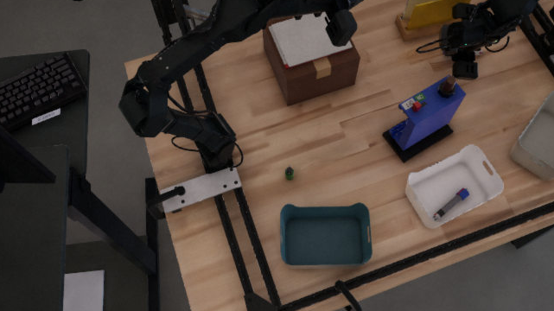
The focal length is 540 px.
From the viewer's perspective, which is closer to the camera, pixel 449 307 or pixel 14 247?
pixel 14 247

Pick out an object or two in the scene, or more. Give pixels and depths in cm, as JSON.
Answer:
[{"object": "grey bin", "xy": [540, 154], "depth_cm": 129.6}, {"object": "teal bin", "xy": [340, 234], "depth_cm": 123.2}, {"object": "carton", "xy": [346, 71], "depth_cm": 130.6}, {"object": "white bin", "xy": [446, 180], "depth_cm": 127.6}, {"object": "keyboard", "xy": [35, 101], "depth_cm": 130.4}, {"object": "yellow panel", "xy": [426, 15], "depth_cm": 136.5}]

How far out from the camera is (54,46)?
2.507 meters

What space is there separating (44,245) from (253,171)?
47.7 cm

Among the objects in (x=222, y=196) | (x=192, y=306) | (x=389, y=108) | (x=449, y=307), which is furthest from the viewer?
(x=449, y=307)

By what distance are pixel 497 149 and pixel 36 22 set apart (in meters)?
2.166

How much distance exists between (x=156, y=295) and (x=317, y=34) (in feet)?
3.795

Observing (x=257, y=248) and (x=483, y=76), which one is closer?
(x=257, y=248)

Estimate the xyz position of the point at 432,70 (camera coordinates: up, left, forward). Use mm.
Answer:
(222, -405, 1398)

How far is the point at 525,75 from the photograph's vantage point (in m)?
1.385

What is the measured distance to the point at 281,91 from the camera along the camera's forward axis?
1.383 meters

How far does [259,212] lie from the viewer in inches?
49.57

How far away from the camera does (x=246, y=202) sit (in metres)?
1.249

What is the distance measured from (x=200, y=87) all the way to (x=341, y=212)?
0.448 m

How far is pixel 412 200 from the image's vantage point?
4.025 ft

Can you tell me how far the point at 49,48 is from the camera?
98.50 inches

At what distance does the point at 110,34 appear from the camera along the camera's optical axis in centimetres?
252.6

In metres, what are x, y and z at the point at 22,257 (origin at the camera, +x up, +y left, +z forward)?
(-0.202, 0.504, 1.093)
